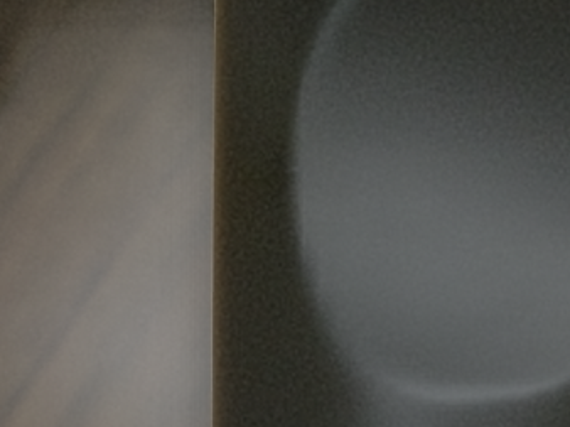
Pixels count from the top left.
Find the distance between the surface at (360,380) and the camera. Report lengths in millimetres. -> 83 millimeters
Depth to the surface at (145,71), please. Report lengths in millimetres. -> 109 millimeters
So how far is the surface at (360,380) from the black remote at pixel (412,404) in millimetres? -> 4 millimeters
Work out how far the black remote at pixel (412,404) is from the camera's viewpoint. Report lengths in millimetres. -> 82 millimeters
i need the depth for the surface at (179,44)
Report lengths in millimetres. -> 109 millimeters
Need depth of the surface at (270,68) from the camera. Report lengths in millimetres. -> 89 millimeters
